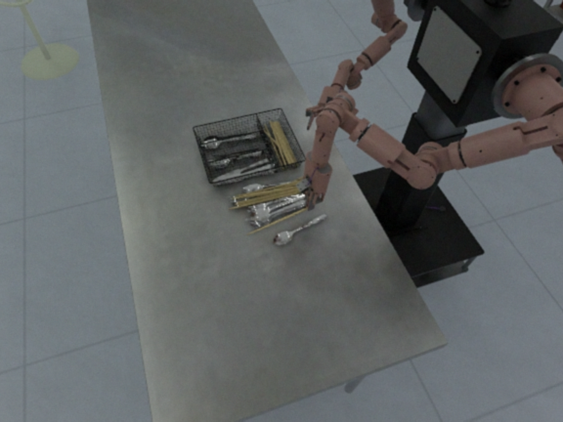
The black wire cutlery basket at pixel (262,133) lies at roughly 1.42m from the camera.
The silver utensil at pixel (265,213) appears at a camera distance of 1.26m.
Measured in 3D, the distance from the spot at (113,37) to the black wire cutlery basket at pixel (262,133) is 0.89m.
